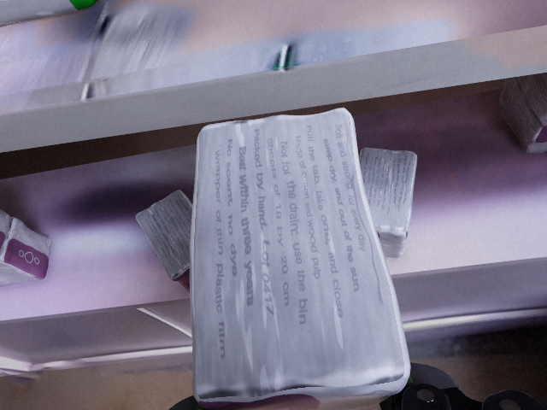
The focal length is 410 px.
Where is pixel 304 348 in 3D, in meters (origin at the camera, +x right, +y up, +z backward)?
(0.009, -0.039, -0.111)

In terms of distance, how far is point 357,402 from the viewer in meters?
0.134

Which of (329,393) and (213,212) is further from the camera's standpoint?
(213,212)

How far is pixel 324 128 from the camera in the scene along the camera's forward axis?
0.486ft

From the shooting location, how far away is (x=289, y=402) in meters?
0.113

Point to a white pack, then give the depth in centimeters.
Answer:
[26, 257], 51.0 centimeters

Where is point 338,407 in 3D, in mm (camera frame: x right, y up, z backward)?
(22, -69, -139)

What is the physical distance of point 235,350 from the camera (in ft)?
0.367

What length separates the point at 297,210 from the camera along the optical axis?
132 millimetres

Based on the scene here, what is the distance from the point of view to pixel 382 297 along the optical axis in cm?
11.6

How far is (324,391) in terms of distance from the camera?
10.8 cm

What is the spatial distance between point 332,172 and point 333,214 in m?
0.017

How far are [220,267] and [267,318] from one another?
21mm

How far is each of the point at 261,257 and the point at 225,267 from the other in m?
0.011

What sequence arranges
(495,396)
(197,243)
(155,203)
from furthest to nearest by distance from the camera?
(155,203)
(197,243)
(495,396)

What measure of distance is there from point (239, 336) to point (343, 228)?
0.045 metres

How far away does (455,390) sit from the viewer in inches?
4.44

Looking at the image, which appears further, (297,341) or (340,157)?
(340,157)
